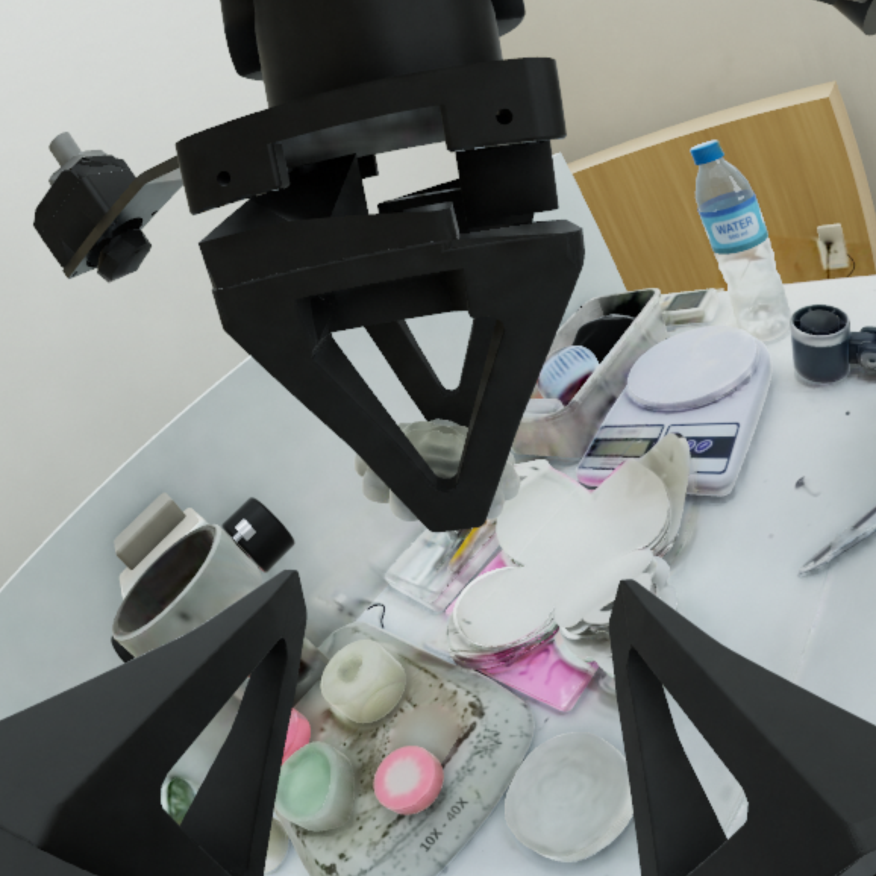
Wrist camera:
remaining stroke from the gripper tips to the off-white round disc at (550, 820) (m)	0.03
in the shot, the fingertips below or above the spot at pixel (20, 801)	above
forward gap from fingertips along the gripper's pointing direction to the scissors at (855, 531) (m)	0.14
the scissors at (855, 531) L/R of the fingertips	right
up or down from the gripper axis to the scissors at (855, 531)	down
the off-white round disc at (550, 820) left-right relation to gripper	right
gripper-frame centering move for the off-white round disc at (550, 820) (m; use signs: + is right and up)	[0.04, -0.20]
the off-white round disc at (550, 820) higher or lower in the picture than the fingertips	lower
